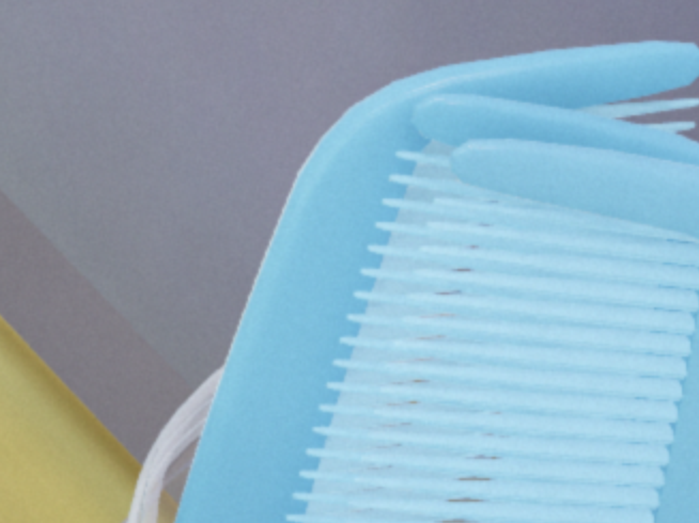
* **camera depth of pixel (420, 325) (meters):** 0.482
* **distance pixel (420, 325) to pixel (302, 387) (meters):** 0.019
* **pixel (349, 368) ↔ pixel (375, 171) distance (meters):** 0.024
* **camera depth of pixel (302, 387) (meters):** 0.495
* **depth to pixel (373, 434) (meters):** 0.489
